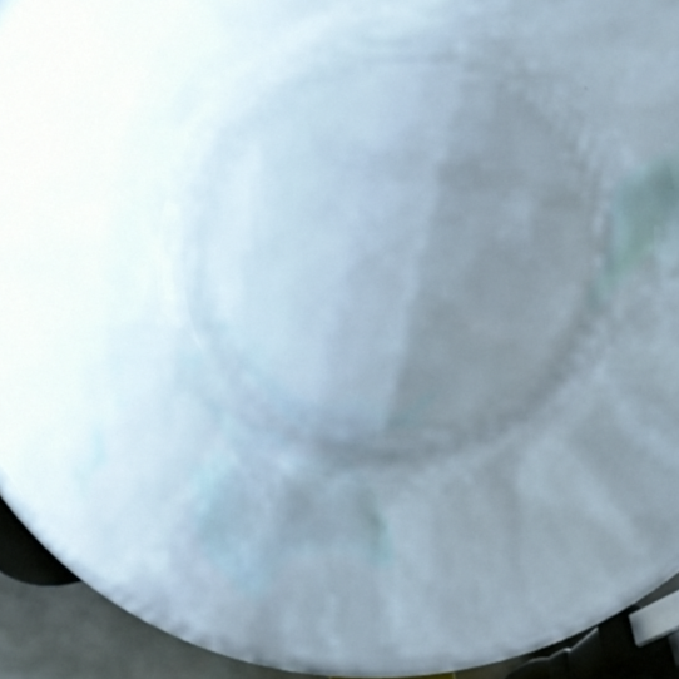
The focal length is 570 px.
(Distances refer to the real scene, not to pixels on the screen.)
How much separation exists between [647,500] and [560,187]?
6.2cm

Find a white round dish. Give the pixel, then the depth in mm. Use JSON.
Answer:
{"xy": [427, 338], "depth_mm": 121}

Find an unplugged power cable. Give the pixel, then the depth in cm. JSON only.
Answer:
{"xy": [630, 648], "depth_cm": 13.0}

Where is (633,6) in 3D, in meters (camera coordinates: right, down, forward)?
(0.046, -0.052, 0.079)

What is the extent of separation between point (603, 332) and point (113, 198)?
0.10m

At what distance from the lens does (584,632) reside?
0.16 metres

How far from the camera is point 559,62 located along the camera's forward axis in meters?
0.10

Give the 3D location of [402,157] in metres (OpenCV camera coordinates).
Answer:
(0.013, -0.036, 0.106)

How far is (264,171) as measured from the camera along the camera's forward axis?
107 millimetres

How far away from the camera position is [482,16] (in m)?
0.09

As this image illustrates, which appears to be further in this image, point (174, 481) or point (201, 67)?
point (174, 481)

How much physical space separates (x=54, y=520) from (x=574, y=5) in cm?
11.5

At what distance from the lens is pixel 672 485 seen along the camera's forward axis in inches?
4.19

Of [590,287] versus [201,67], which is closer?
[201,67]

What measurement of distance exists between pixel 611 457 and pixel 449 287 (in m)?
0.05

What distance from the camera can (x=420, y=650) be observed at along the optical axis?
0.11 metres

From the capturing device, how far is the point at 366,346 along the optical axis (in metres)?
0.12

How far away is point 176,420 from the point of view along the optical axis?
115mm

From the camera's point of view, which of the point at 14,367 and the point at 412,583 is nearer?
the point at 14,367
